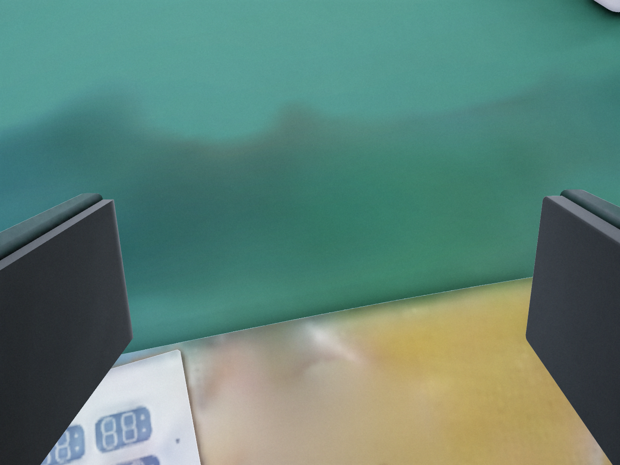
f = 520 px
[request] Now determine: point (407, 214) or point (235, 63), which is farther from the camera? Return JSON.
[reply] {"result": "point (235, 63)"}
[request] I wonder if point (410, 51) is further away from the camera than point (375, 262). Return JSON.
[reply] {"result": true}
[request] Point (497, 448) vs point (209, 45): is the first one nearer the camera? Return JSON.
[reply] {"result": true}
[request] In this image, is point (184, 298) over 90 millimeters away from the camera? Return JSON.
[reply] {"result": true}
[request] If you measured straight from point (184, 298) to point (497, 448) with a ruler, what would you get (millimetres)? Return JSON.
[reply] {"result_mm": 111}
